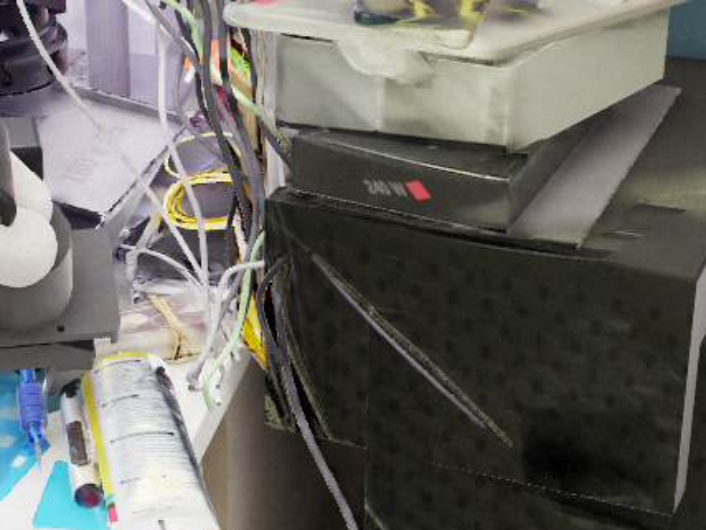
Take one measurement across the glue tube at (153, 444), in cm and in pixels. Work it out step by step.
Actual size ~ 5.0 cm
Endpoints: (97, 457), (189, 437)
Apparent size = sqrt((189 - 97)**2 + (457 - 437)**2) = 94 px
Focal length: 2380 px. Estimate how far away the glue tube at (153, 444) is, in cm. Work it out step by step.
Depth = focal length * actual size / apparent size = 2380 * 5.0 / 94 = 126.6 cm
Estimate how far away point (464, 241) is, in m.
1.270
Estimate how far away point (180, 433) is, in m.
1.263
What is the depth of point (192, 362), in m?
1.379
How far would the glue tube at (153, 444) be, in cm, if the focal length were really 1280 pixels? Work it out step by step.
Depth = focal length * actual size / apparent size = 1280 * 5.0 / 94 = 68.1 cm
